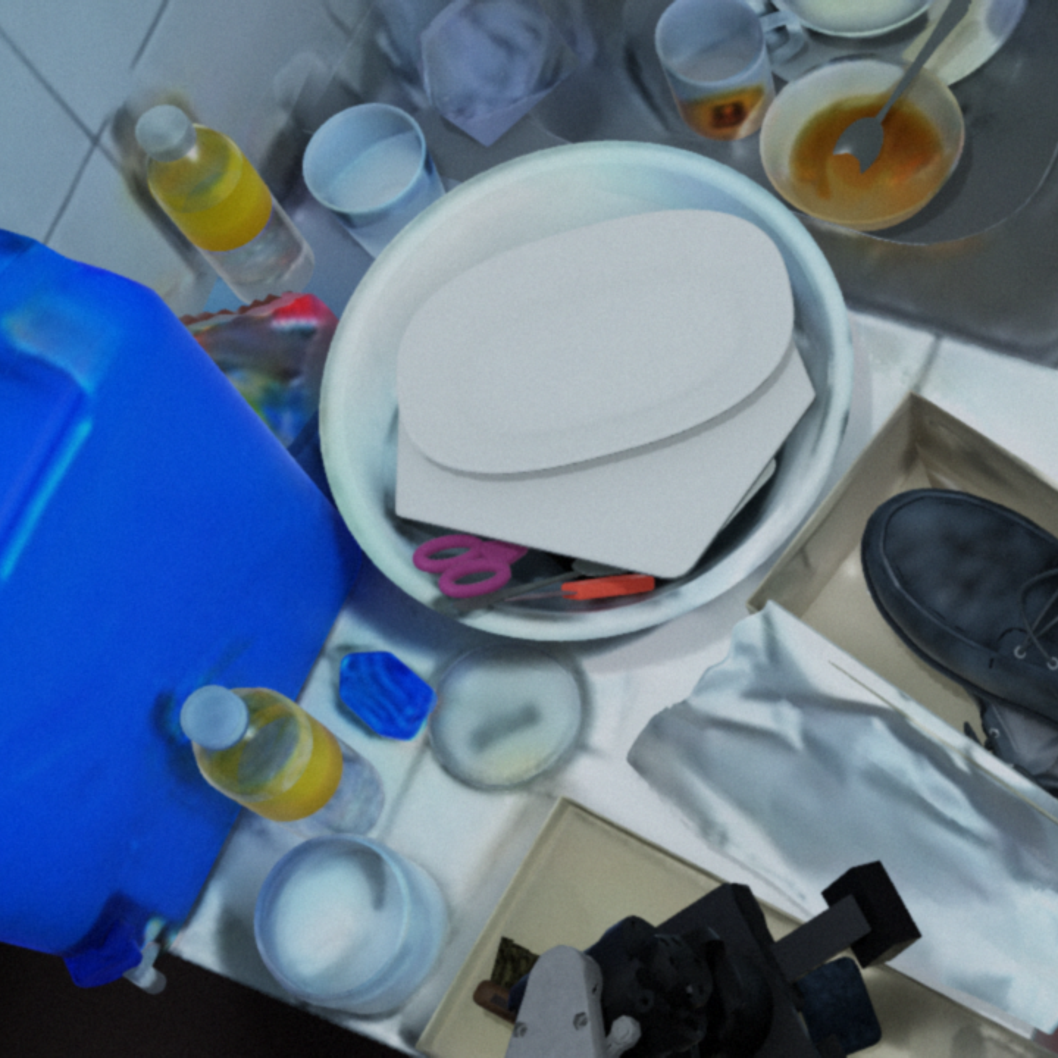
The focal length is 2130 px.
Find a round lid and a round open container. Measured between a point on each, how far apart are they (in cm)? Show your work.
Round lid: pixel (525, 733), depth ≈ 127.6 cm
Round open container: pixel (379, 904), depth ≈ 120.6 cm
Difference in the image plane ≈ 11.5 cm
Depth difference = 127.6 - 120.6 = 7.0 cm
Straight-line distance = √(difference in the image plane² + depth difference²) = √(11.5² + 7.0²) = 13.5 cm
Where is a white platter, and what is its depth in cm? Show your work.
Position in the image: (616, 362)
Edge pixels: (397, 390), (791, 292)
Apparent size = √((791 - 397)² + (390 - 292)²) = 406 px
True size ≈ 24.4 cm
Depth = focal length · true size / apparent size = 2130 · 24.4 / 406 = 128.0 cm
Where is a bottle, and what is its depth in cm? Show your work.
Position in the image: (237, 219)
Edge pixels: (194, 245), (268, 190)
Apparent size = √((268 - 194)² + (245 - 190)²) = 92 px
True size ≈ 5.6 cm
Depth = focal length · true size / apparent size = 2130 · 5.6 / 92 = 129.7 cm
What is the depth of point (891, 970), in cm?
117.2
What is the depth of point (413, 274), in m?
1.305
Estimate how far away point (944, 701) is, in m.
1.252
